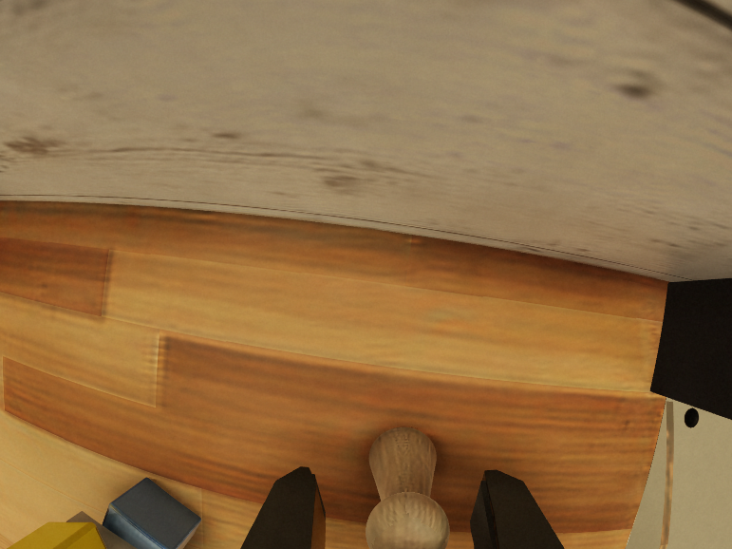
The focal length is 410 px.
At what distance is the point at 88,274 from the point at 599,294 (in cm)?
20.4

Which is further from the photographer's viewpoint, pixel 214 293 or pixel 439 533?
pixel 214 293

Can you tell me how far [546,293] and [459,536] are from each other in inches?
3.83

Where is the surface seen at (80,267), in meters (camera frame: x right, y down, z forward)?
(-0.123, -0.005, 0.147)

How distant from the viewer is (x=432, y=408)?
135 mm

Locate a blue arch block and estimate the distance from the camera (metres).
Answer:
(175, 523), 0.124 metres

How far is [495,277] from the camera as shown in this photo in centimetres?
13.6

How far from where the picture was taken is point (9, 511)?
0.473 feet

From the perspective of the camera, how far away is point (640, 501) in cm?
12.6

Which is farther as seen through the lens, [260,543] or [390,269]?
[390,269]

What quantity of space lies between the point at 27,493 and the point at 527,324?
0.258 meters

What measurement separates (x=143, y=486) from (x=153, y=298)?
76mm

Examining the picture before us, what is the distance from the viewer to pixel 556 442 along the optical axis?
13.1 centimetres

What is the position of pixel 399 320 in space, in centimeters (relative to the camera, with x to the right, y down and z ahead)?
(1.1, 1.6, 13.8)

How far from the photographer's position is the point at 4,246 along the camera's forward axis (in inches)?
5.99

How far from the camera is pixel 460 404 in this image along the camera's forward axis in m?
0.134

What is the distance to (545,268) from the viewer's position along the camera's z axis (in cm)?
13.6
